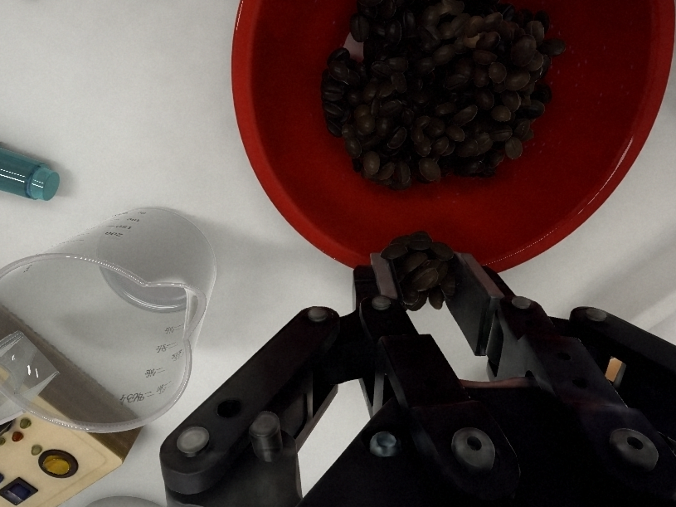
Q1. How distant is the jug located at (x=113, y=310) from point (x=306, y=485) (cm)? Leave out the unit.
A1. 19.1

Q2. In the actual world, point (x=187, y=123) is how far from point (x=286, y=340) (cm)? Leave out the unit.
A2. 15.6

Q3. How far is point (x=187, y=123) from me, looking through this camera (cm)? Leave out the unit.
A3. 21.9

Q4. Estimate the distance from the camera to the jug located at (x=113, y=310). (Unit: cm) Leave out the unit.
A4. 24.3

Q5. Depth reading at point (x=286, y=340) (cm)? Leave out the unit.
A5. 10.6

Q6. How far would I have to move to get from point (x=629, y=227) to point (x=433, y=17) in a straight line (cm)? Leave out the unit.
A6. 16.6

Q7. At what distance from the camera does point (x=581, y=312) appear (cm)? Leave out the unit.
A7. 12.2

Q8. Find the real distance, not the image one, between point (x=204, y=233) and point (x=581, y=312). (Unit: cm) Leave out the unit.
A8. 18.9

